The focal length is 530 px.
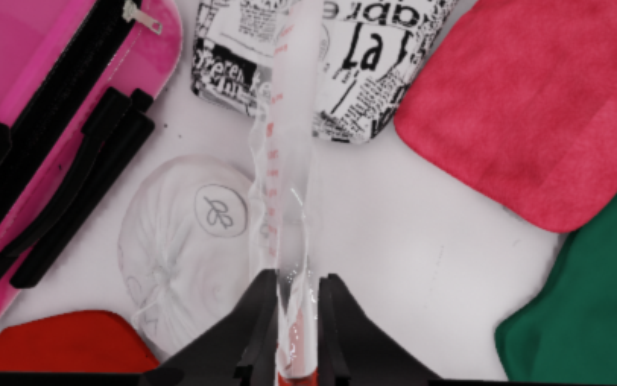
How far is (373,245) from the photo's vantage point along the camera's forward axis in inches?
17.04

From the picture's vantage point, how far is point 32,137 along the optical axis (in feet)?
1.224

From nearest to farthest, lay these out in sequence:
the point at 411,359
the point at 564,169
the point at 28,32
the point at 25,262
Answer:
the point at 411,359 < the point at 28,32 < the point at 564,169 < the point at 25,262

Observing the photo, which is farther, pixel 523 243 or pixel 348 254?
pixel 348 254

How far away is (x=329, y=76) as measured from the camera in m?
0.426

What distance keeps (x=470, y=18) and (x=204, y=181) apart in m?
0.249

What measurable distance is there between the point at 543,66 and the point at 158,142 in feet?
1.093

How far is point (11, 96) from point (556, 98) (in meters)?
0.378

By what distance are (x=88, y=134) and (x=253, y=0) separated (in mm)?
176

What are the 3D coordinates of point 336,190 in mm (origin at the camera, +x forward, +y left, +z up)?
(446, -24, 2)

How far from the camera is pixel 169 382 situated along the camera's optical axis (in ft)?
0.245

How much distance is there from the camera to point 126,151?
0.449m

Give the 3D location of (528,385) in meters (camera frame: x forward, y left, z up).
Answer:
(0.033, -0.014, -0.012)

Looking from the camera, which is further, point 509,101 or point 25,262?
point 25,262

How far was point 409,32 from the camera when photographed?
0.424 meters

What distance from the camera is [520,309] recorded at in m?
0.393

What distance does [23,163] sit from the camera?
37.8 centimetres

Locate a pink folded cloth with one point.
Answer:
[555,44]
